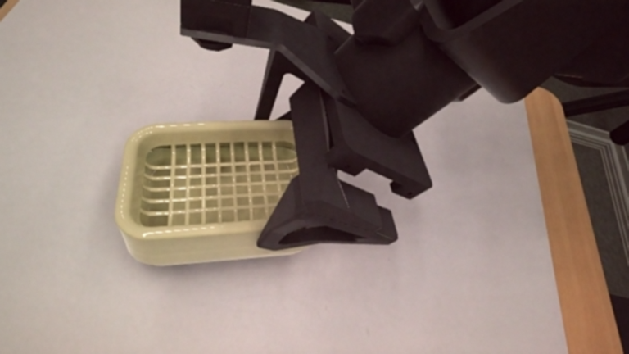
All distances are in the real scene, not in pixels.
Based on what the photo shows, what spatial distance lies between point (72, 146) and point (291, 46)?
210 mm

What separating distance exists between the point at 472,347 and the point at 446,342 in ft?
0.067

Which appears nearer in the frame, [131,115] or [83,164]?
[83,164]

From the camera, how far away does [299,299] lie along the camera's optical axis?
0.259 metres

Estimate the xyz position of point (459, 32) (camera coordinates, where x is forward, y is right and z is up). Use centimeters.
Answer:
(13.1, 5.1, 5.1)

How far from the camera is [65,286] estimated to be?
23.2 cm

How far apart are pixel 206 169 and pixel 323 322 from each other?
5.60 inches

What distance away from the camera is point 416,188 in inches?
7.25

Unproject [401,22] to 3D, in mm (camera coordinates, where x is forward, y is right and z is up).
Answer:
(148, 35, 61)

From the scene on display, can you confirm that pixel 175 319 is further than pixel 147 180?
No

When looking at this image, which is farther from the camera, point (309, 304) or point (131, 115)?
point (131, 115)

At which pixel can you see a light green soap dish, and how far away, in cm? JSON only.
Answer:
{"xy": [165, 240], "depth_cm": 20.6}

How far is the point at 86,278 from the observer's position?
23.6cm

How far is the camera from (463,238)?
312 mm

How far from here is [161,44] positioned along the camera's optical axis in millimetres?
340

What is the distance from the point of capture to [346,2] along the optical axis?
4.798 feet

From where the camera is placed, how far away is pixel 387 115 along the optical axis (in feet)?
0.565

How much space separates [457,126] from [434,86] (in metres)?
0.232
